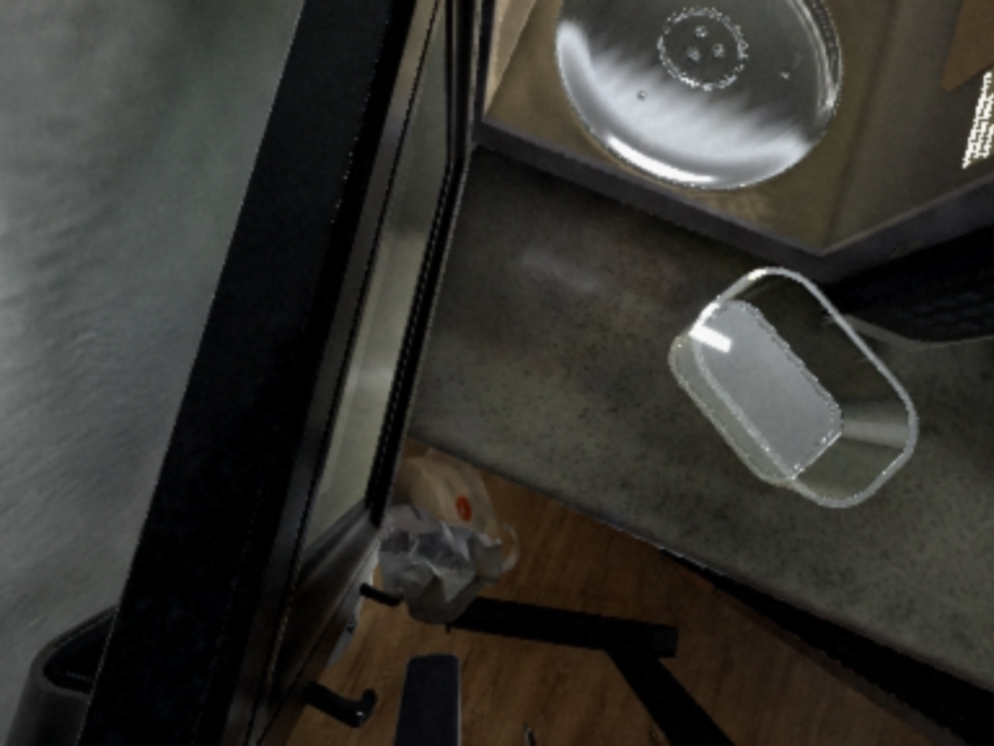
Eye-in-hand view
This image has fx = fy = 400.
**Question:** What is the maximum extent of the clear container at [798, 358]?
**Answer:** 20.1 centimeters

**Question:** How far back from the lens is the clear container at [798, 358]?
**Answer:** 39.3 centimeters

